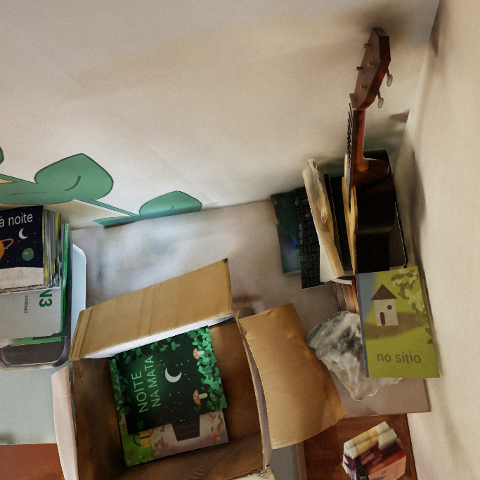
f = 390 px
check: width of the dark green books at column 178, row 379 < 0.4 metres? Return JSON.
=> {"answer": true}
the depth at the small books at column 372, row 445? Give it in m. Return JSON.
=> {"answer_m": 0.724}
How much distance separates the camera from the small guitar? Give it in m. Return JSON.
=> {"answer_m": 0.664}
